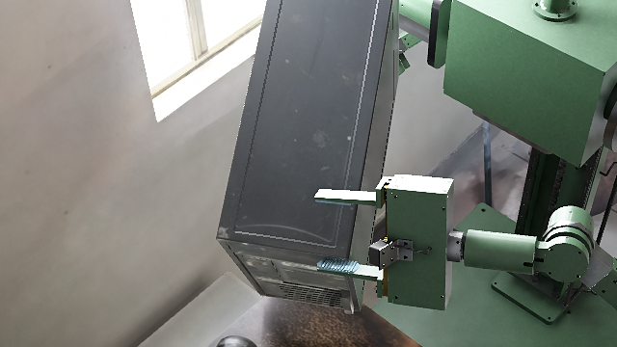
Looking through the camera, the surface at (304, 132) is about 1.21 m away.
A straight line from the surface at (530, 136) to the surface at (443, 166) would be 1.21 m long.
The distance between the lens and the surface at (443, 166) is 2.72 m.
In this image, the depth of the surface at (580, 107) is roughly 1.40 m.
